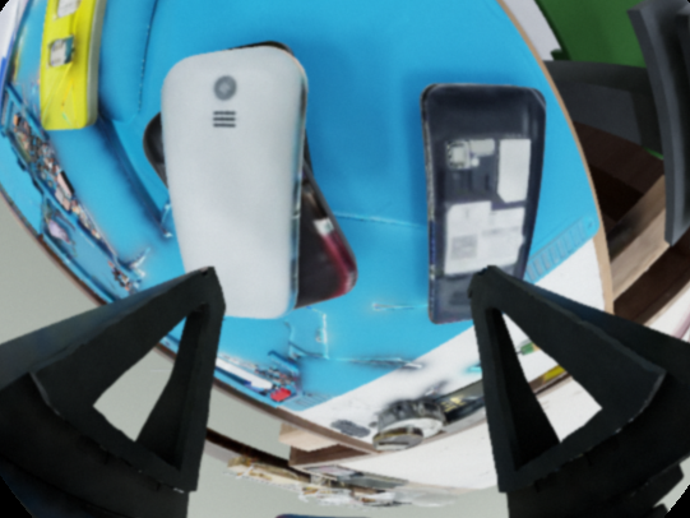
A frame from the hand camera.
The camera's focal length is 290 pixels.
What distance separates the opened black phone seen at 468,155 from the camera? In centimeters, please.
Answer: 11.0cm or so.
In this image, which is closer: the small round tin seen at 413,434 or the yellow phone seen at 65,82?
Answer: Closer: the yellow phone
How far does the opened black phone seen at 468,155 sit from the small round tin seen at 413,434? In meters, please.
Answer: My estimate is 0.272m.
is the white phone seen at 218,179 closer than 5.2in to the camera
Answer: Yes
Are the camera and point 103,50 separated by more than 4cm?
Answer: Yes
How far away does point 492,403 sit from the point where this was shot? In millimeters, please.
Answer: The depth is 66mm.
